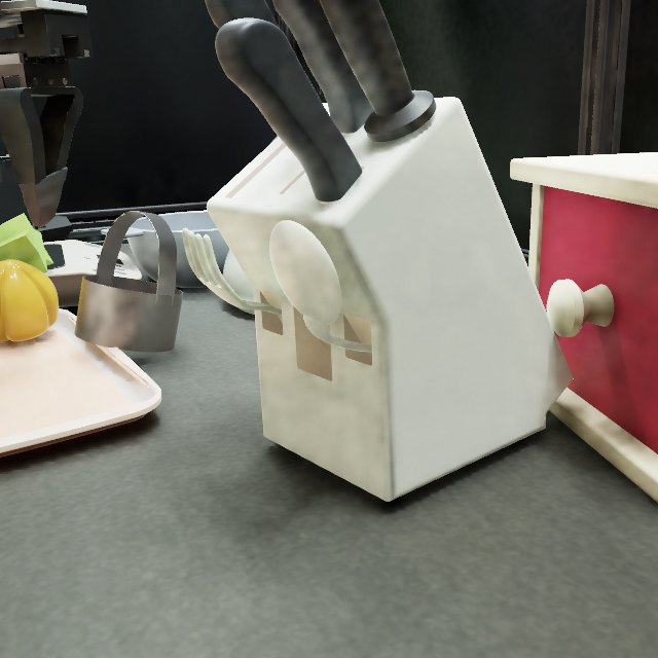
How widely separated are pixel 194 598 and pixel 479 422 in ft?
0.396

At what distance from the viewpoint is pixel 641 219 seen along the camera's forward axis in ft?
0.864

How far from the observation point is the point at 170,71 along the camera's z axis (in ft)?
3.134

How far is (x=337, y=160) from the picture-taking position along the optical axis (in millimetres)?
211

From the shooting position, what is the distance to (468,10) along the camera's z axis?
635 millimetres

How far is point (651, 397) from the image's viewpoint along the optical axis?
10.46 inches

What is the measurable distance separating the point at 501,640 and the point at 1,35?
97.9 cm

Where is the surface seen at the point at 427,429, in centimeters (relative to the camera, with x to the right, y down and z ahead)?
(3.4, 3.5, 25.1)

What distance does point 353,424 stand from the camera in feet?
0.829

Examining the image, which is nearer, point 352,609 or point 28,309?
point 352,609

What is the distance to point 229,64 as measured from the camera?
18.7cm

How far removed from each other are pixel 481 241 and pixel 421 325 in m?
0.039

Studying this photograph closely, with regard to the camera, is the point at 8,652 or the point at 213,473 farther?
the point at 213,473

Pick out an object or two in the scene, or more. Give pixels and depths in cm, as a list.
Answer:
- toy fork (215,282): 25.1 cm
- toy sharpening steel (359,27): 20.7 cm
- toy spoon (299,250): 20.9 cm
- steel biscuit cutter (114,313): 39.9 cm
- toy knife (302,120): 20.0 cm

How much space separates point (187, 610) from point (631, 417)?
0.588 feet

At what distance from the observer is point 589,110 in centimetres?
49.8

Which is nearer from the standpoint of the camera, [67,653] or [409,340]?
[67,653]

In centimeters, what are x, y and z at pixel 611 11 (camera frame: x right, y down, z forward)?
(18.2, -20.5, 46.8)
